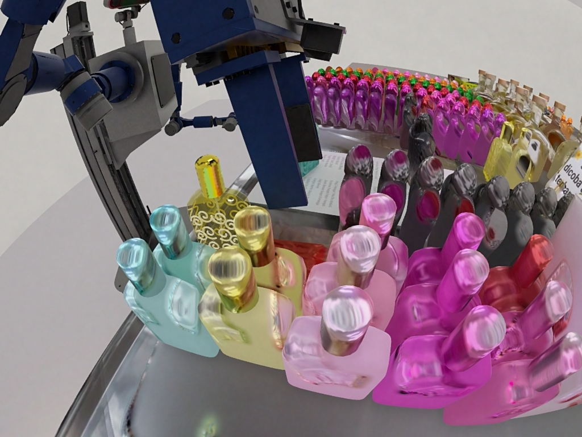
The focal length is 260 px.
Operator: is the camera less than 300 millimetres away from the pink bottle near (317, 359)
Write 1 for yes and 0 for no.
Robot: 1
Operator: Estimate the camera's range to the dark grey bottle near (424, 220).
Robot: 199 millimetres.
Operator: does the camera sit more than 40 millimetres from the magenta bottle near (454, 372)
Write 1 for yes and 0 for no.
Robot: 1
